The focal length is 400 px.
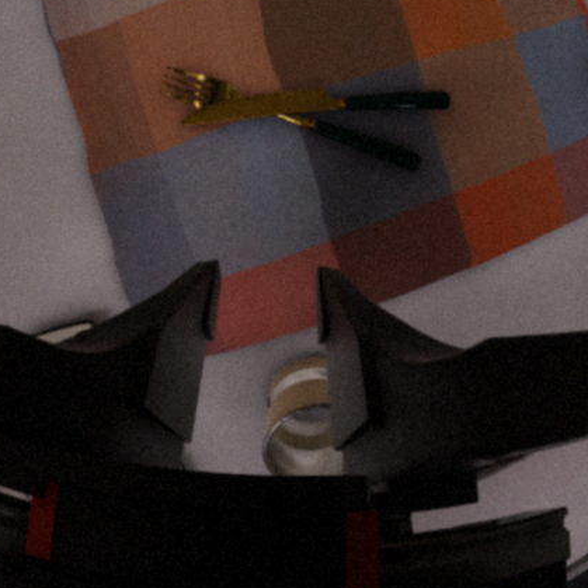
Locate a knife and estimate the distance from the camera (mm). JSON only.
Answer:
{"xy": [268, 108], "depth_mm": 254}

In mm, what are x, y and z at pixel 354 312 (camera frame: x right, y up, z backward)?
(16, -5, -105)

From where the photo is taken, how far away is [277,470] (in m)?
0.271

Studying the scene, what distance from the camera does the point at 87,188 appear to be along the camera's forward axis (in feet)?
0.895

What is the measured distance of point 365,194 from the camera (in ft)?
0.941

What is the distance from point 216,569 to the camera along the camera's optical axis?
0.028 m

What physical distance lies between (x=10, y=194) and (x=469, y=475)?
35.2 centimetres

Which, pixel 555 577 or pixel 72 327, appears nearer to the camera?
pixel 555 577

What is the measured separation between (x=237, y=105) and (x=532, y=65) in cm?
24.9

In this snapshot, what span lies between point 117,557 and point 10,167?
0.341 meters

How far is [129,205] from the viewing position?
0.276 m

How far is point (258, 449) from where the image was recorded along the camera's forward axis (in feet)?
1.178

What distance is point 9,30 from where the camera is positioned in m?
0.221

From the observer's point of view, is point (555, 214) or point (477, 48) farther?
point (555, 214)

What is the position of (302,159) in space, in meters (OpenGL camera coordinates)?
(0.006, 0.095, -0.274)

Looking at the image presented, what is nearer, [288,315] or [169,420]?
[169,420]

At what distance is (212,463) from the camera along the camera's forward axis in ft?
1.189

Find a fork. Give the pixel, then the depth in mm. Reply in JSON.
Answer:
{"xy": [338, 136], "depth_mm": 263}

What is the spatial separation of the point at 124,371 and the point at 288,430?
27.8 centimetres
